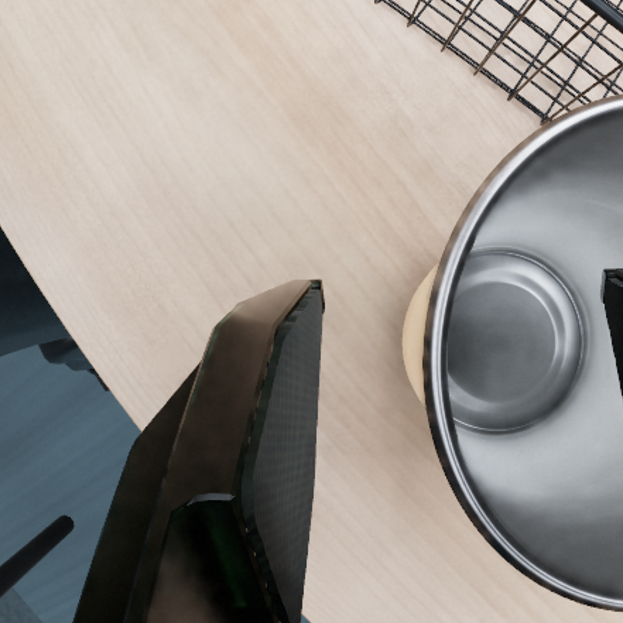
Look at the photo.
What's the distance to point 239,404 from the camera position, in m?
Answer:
0.070 meters.
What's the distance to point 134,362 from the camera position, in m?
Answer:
0.208 meters.
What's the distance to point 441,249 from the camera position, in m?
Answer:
0.211 meters.
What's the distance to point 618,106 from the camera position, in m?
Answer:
0.098 meters.
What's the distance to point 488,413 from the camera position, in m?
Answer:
0.209 meters.
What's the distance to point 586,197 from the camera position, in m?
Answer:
0.151 meters.
